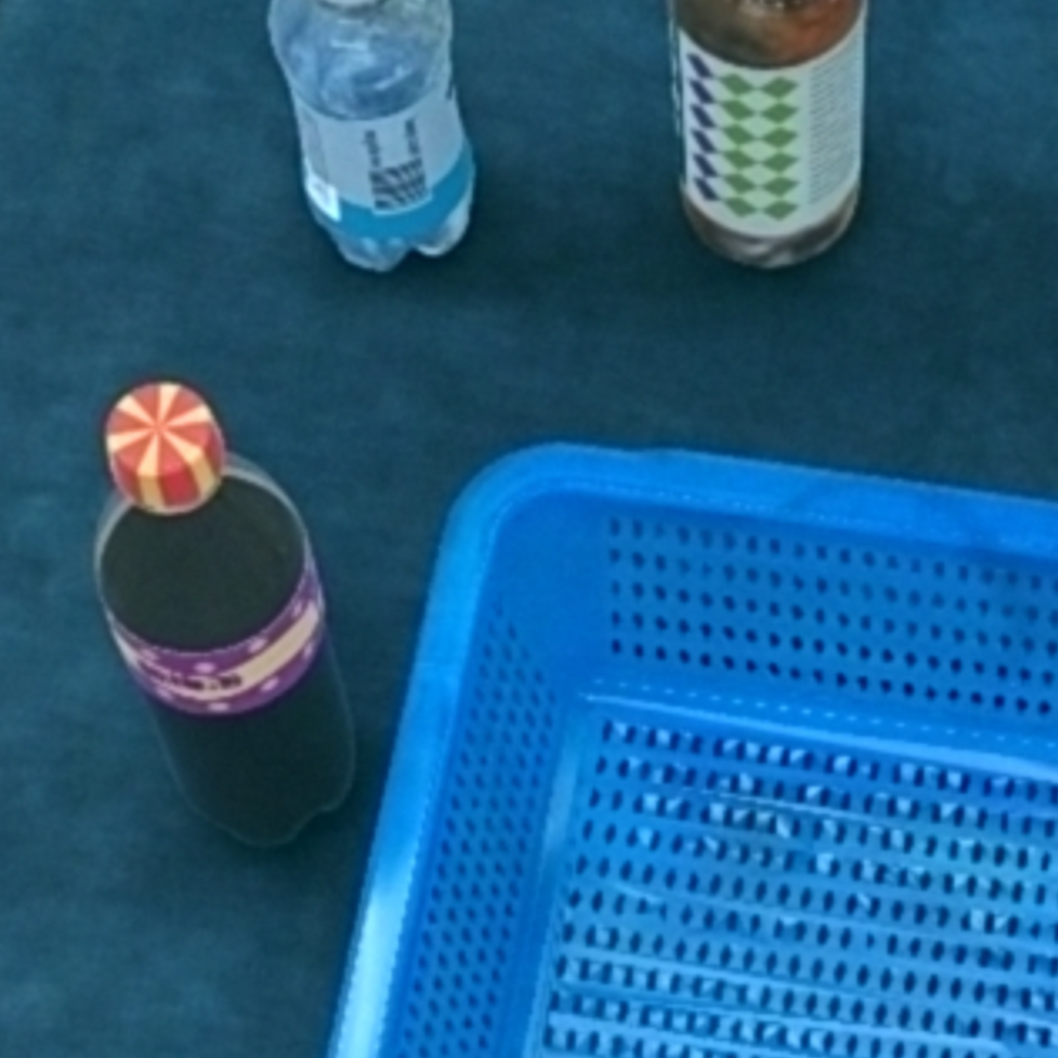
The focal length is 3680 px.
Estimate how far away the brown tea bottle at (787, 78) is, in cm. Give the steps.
True span ≈ 6.4 cm
Edge pixels: (672, 78), (863, 78)
Span in the image = 863 − 672 = 191 px
Distance from the camera = focal length × true span / span in the image = 3680 × 6.4 / 191 = 123.3 cm
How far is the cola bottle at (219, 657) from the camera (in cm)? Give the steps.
True span ≈ 6.0 cm
Edge pixels: (137, 683), (327, 625)
Span in the image = √((327 − 137)² + (683 − 625)²) = 199 px
Distance from the camera = focal length × true span / span in the image = 3680 × 6.0 / 199 = 111.0 cm
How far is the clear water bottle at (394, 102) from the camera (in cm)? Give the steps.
True span ≈ 5.4 cm
Edge pixels: (298, 122), (455, 91)
Span in the image = √((455 − 298)² + (122 − 91)²) = 160 px
Distance from the camera = focal length × true span / span in the image = 3680 × 5.4 / 160 = 124.2 cm
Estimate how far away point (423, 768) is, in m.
1.124
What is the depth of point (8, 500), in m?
1.286
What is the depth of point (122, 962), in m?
1.210
